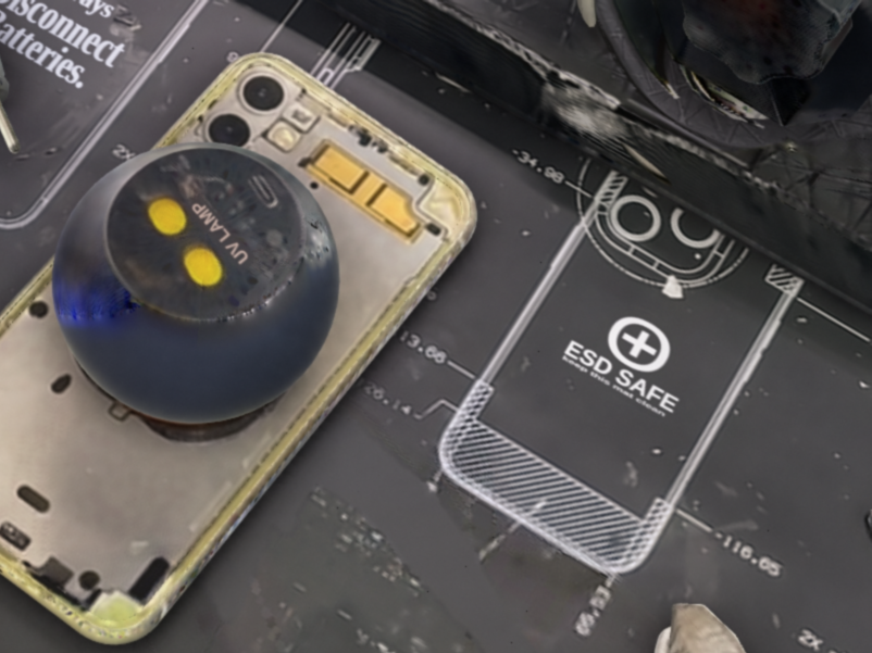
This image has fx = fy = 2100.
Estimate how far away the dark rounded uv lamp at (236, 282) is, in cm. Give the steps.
Real size ≈ 6.3 cm
Edges: (52, 282), (340, 282)
Size in the image = 340 − 52 = 288 px
Distance = focal length × real size / size in the image = 2100 × 6.3 / 288 = 45.9 cm
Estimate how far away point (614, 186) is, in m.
0.54
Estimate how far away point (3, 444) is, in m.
0.48
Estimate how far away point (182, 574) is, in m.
0.47
